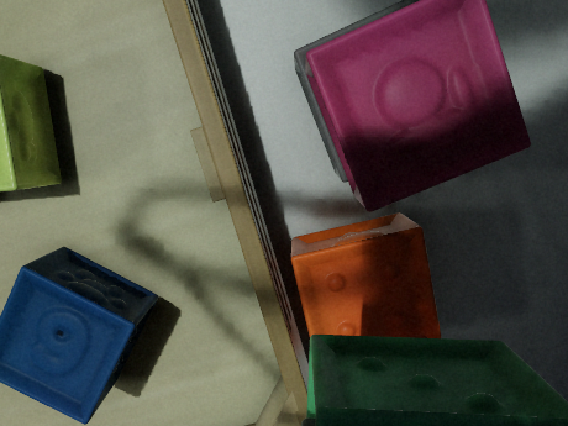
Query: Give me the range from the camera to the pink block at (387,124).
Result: Around 208 mm
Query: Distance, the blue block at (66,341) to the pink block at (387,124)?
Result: Around 162 mm
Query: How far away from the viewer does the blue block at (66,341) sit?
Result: Around 264 mm
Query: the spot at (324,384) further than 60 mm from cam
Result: Yes
